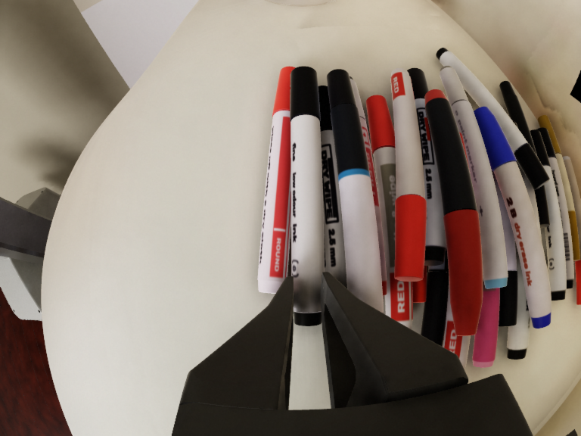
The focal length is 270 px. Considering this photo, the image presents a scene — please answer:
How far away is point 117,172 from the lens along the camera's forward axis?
5.96 inches

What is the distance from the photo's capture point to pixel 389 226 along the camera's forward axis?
13.0 cm

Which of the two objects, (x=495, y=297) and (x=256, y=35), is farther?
(x=256, y=35)

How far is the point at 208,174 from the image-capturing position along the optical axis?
0.15 metres

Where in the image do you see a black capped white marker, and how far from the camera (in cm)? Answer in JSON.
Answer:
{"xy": [308, 219], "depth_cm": 12.3}

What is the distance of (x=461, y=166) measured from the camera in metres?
0.11

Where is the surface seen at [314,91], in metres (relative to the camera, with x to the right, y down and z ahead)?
(0.013, -0.069, 0.135)

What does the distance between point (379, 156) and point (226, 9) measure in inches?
8.11

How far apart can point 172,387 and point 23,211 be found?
2.404 feet

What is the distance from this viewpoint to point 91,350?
12.1 cm

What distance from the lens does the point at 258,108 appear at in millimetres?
163

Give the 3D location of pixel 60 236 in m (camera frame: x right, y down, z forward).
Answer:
(-0.161, 0.013, 0.139)

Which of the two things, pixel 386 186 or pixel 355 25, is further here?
pixel 355 25

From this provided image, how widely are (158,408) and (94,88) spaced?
2.976 ft

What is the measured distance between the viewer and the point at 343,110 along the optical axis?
0.13 meters

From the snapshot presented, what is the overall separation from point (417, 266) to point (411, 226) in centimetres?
1.8

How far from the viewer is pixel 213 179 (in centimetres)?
15.0

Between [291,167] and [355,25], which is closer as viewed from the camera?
[291,167]

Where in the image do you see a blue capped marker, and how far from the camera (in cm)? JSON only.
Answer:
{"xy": [517, 216], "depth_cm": 11.8}
